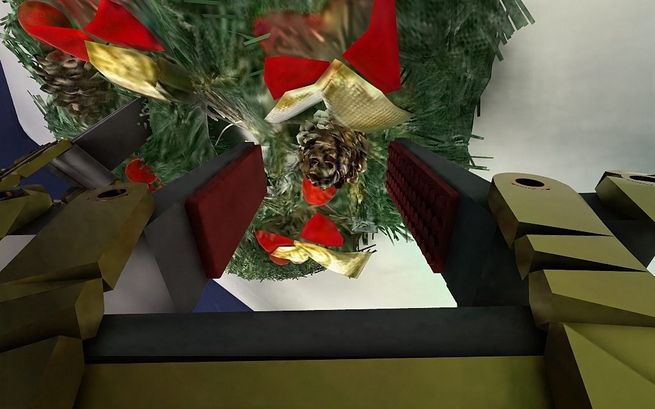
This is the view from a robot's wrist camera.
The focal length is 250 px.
the spot at column 528, row 121 ahead of fingertips along the gripper's axis: 0.05 meters.
fingertip offset to the spot at column 389, row 296: 0.08 meters right, 0.20 meters down and 0.11 meters forward.
Euclidean distance to the spot at column 411, row 277 from fingertips: 0.20 meters.
sideways alignment to the spot at column 528, row 121: 0.12 meters right.
Cam-frame TCP up/down to face the spot at column 528, row 121: Up.
